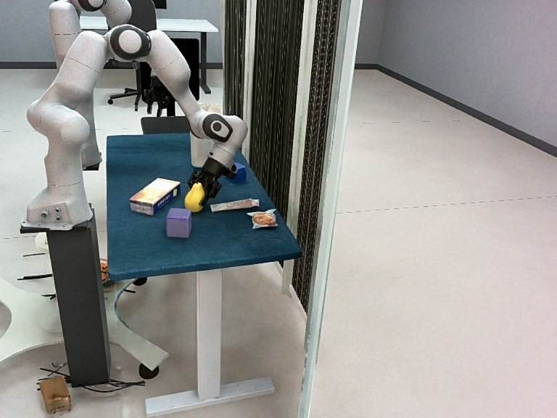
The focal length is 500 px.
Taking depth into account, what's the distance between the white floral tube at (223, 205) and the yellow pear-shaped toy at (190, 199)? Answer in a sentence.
The 3D distance between the white floral tube at (223, 205) and the yellow pear-shaped toy at (190, 199) comes to 0.13m.
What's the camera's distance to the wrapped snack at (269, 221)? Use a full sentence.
The distance between the camera and the wrapped snack at (269, 221) comes out to 1.76m.
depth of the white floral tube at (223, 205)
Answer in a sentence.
The camera sees the white floral tube at (223, 205) at a depth of 1.86m.
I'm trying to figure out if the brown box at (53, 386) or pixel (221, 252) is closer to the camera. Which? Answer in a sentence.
Comparing how far the brown box at (53, 386) and pixel (221, 252) are from the camera, the nearer is pixel (221, 252).
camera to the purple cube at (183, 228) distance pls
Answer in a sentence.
The camera is separated from the purple cube at (183, 228) by 1.65m.
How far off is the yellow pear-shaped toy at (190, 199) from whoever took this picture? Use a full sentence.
The distance between the camera and the yellow pear-shaped toy at (190, 199) comes out to 1.79m.
